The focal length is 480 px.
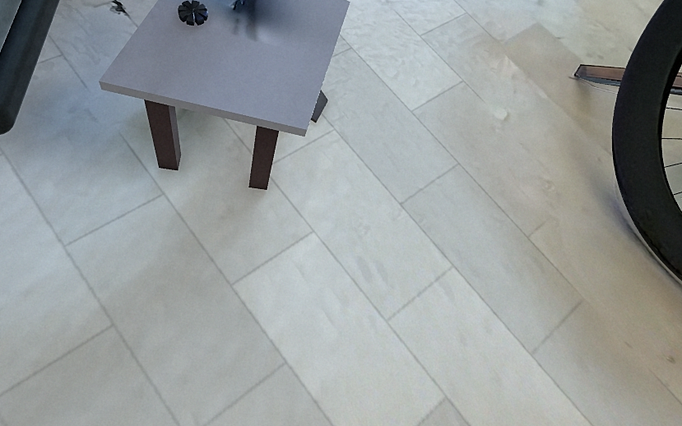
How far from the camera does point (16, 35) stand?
0.625m

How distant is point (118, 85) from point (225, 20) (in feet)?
0.507

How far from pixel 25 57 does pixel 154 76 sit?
26.3cm

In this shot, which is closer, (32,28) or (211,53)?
(211,53)

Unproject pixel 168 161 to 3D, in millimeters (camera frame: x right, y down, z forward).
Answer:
(-254, -76, 684)

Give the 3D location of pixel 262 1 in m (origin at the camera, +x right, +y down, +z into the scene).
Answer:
(-0.101, -0.267, 0.597)

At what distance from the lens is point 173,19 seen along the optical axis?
0.553 metres

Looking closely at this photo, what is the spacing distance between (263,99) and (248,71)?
0.140 feet

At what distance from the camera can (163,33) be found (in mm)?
541

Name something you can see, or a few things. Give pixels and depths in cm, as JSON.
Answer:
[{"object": "black segmented disc", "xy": [196, 16], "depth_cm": 55.2}, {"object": "grey topped low stool", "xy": [259, 20], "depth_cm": 58.3}]

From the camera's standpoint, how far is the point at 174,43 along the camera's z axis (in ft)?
1.769

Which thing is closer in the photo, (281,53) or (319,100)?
(281,53)

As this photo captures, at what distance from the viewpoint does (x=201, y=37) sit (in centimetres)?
55.2

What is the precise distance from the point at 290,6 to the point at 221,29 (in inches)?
3.85

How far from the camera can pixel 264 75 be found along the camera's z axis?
550 millimetres

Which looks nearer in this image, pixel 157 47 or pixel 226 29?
pixel 157 47

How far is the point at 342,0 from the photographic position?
631 mm

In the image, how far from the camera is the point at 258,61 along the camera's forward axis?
0.556 metres
